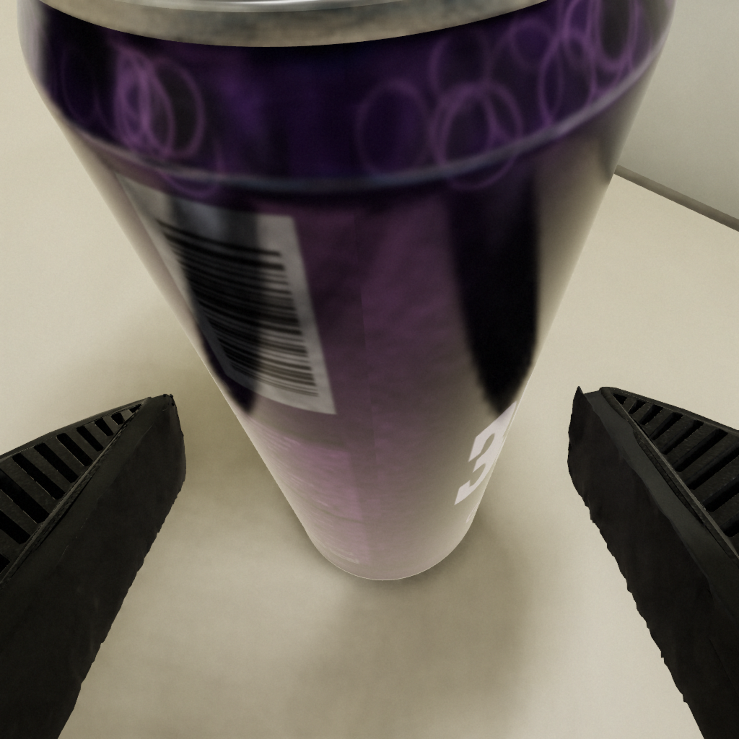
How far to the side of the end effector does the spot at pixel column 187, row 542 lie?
59mm to the left
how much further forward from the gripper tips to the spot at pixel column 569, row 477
35mm
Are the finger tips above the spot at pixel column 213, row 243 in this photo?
No
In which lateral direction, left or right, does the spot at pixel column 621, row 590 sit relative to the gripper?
Right
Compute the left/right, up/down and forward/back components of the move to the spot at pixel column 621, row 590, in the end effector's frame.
71mm to the right / 56mm down / 7mm forward
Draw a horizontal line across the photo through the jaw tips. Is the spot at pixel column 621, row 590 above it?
No
